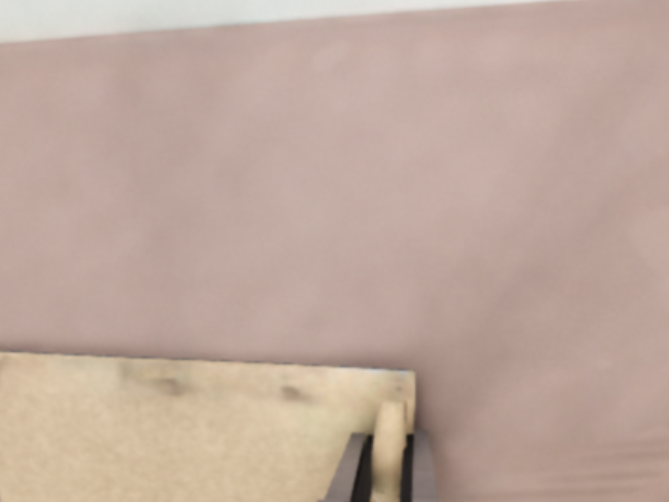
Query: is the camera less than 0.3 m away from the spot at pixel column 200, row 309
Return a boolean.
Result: True
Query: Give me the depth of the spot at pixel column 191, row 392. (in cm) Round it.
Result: 18 cm
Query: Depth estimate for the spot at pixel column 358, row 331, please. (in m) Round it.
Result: 0.17 m
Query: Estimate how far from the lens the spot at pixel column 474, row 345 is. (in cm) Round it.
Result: 17 cm
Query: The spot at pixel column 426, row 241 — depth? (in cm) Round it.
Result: 16 cm
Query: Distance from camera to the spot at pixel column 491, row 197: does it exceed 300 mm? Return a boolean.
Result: False
